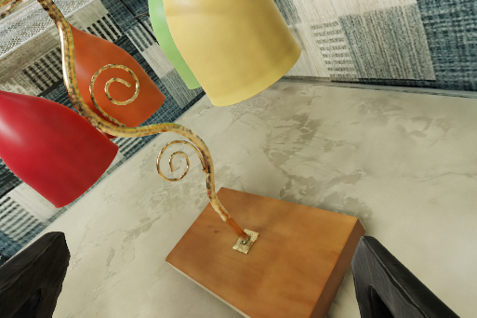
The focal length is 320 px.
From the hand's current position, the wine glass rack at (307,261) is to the right.
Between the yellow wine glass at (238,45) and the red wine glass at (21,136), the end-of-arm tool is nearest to the yellow wine glass.
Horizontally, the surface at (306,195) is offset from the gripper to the right.
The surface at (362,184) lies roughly 289 mm from the fingertips.
